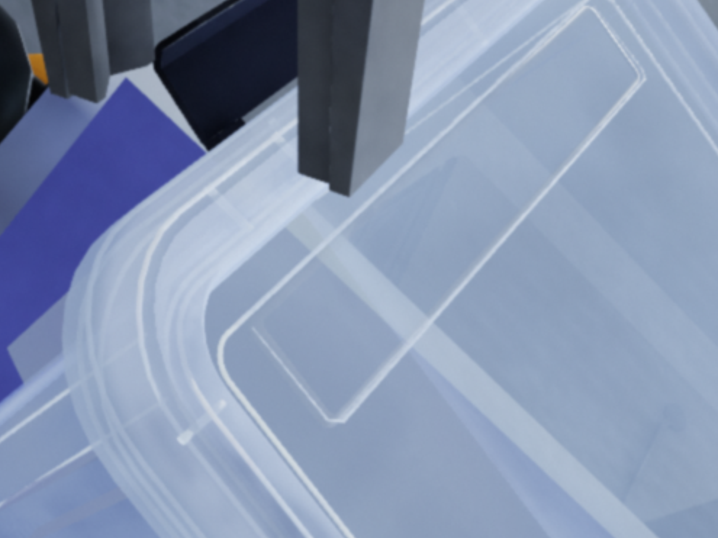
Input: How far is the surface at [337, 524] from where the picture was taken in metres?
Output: 0.289 m
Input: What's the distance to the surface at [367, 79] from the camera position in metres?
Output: 0.250 m
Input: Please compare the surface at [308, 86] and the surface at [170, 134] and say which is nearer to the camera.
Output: The surface at [308, 86]
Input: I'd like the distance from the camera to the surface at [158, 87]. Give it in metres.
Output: 0.547 m
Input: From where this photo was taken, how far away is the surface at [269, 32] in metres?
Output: 0.353 m
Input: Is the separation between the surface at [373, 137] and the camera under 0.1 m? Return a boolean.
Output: False
